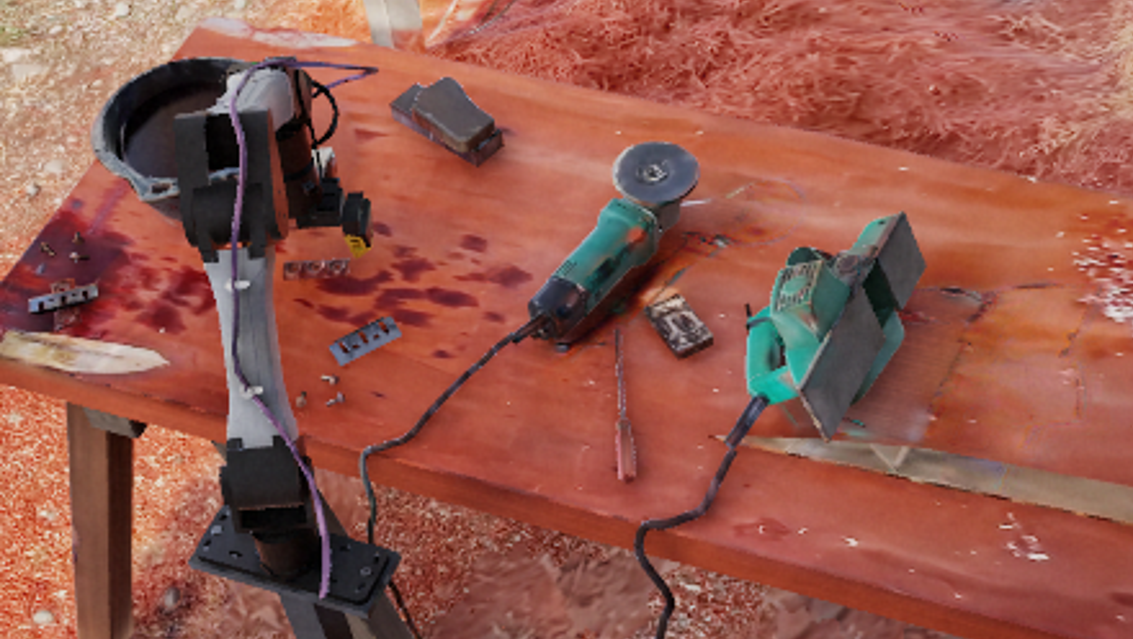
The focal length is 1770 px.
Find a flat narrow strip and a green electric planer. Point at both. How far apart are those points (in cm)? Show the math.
Flat narrow strip: at (871, 459), depth ~ 191.0 cm
Green electric planer: at (861, 289), depth ~ 190.0 cm
Offset across the image ~ 18.2 cm
Depth offset = 191.0 - 190.0 = 1.0 cm
Total distance = sqrt(offset across the image**2 + depth offset**2) = sqrt(18.2**2 + 1.0**2) = 18.2 cm
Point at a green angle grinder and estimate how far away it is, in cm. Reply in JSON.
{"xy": [655, 204], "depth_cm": 204.8}
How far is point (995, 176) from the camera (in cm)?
216.1
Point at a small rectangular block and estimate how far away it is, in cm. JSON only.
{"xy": [686, 325], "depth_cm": 203.0}
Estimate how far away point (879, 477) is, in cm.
190.2
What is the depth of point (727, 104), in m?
3.008
